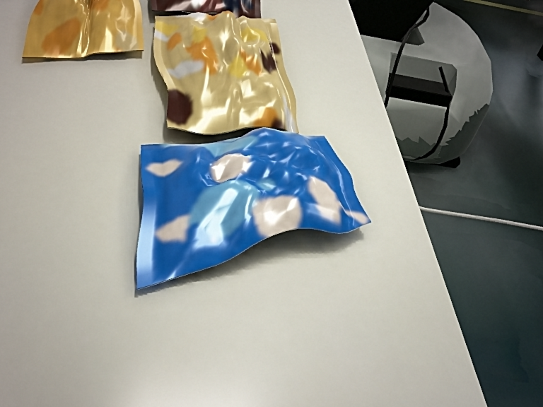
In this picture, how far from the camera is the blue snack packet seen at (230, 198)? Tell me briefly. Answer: I'd estimate 223mm.
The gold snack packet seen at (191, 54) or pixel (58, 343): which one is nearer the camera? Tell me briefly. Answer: Looks like pixel (58, 343).
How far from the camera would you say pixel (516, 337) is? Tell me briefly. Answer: Close to 1278mm.
